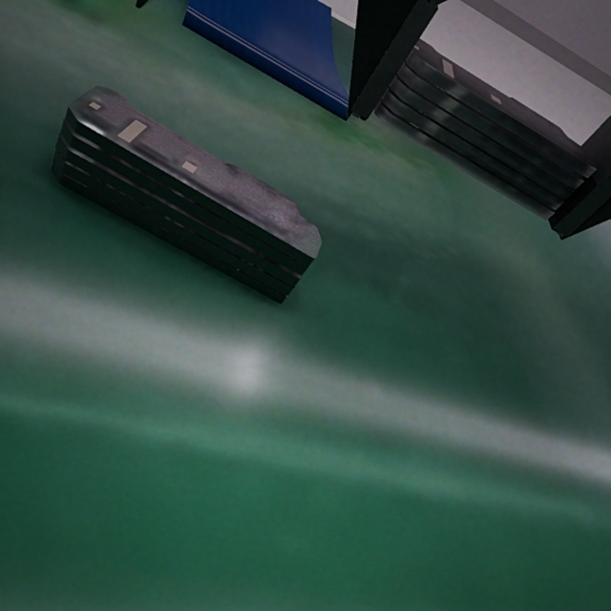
Question: Let me know the depth of the point at (151, 129).
Answer: Around 16.3 cm.

Question: Tell me which of the point at (367, 81) and the point at (337, 104) is more distant from the lens.
Answer: The point at (337, 104).

Question: Measure how far the point at (503, 167) and the point at (151, 129) are from each other.
Answer: Around 11.0 cm.

Question: the depth at the point at (307, 263)?
Answer: Around 16.3 cm.

Question: what is distance of the point at (267, 221) to the camera
Answer: Around 16.2 cm.

Question: I want to know how far the point at (307, 263) is from the point at (267, 221).
Answer: Around 1.6 cm.

